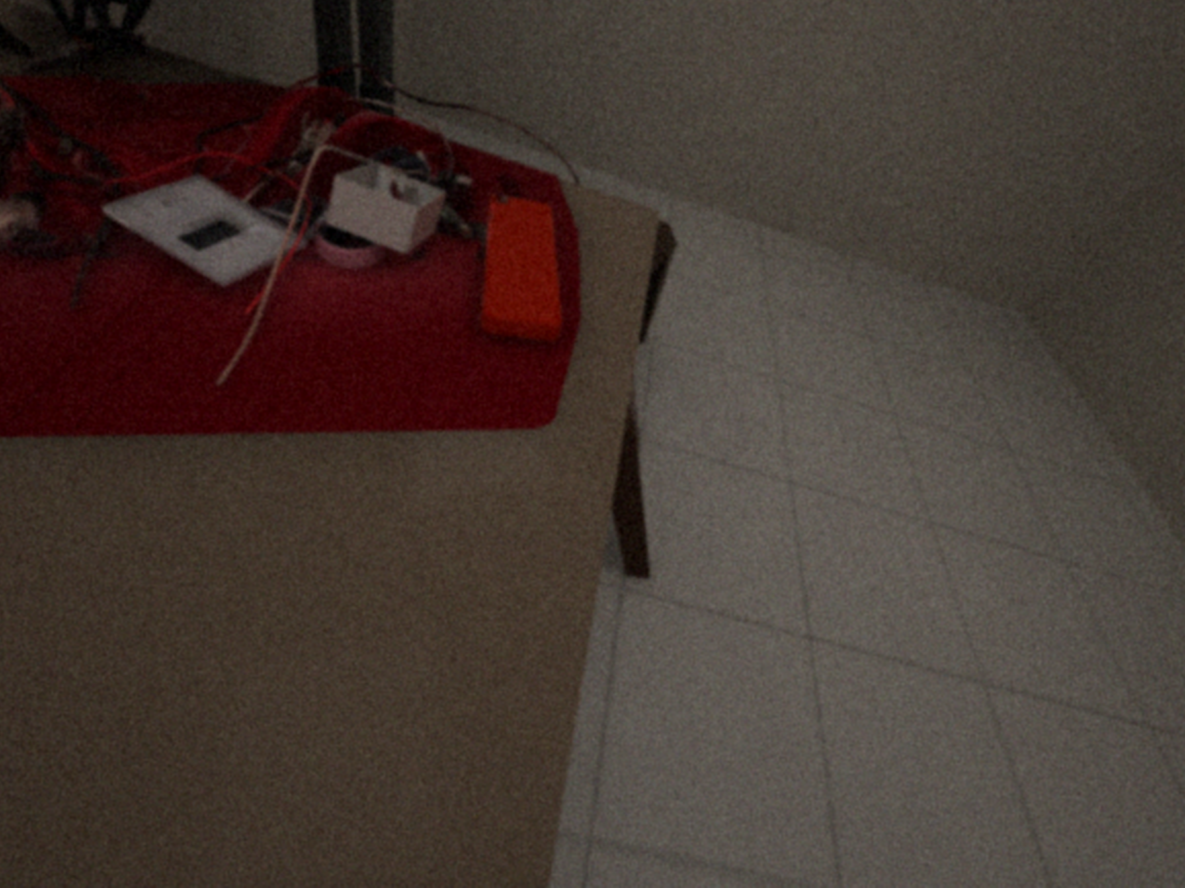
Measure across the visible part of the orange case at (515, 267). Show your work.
Actual size ~ 7.7 cm
Edge pixels: (484, 267), (557, 267)
Size in pixels = 557 - 484 = 73 px
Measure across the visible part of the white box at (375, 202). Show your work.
Actual size ~ 10.8 cm
Edge pixels: (332, 186), (436, 225)
Size in pixels = sqrt((436 - 332)**2 + (225 - 186)**2) = 111 px
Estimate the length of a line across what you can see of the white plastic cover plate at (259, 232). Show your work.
Actual size ~ 13.0 cm
Edge pixels: (147, 190), (266, 264)
Size in pixels = sqrt((266 - 147)**2 + (264 - 190)**2) = 140 px
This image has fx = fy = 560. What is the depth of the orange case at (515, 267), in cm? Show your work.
Depth = focal length * actual size / size in pixels = 560 * 7.7 / 73 = 59.1 cm
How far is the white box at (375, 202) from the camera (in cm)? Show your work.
Depth = focal length * actual size / size in pixels = 560 * 10.8 / 111 = 54.5 cm
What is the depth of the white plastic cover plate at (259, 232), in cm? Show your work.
Depth = focal length * actual size / size in pixels = 560 * 13.0 / 140 = 52.0 cm
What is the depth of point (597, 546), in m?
0.410
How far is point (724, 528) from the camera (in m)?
1.436
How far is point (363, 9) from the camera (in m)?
1.175
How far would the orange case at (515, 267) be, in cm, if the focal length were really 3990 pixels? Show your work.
Depth = focal length * actual size / size in pixels = 3990 * 7.7 / 73 = 420.9 cm
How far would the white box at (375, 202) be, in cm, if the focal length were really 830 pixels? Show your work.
Depth = focal length * actual size / size in pixels = 830 * 10.8 / 111 = 80.8 cm
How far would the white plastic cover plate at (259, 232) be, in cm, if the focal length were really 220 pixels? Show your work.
Depth = focal length * actual size / size in pixels = 220 * 13.0 / 140 = 20.4 cm
